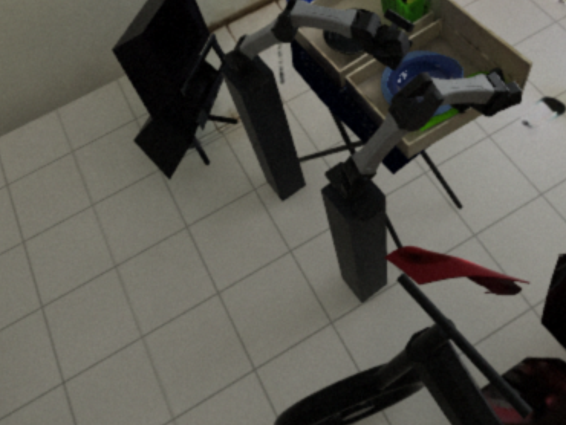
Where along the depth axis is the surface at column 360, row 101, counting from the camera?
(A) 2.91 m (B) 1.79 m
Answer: B
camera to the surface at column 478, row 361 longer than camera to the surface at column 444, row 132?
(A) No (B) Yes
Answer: A
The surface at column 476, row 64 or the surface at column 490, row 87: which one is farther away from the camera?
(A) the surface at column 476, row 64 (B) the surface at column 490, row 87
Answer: A
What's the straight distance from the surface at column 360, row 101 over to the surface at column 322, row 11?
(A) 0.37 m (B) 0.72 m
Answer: A
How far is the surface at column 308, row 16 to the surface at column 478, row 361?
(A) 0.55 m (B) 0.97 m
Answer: B
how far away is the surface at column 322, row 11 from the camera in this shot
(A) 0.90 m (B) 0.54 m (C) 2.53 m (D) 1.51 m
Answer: D
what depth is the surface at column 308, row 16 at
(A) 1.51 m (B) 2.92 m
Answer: A
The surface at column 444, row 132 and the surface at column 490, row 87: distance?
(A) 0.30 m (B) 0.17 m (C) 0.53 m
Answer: A
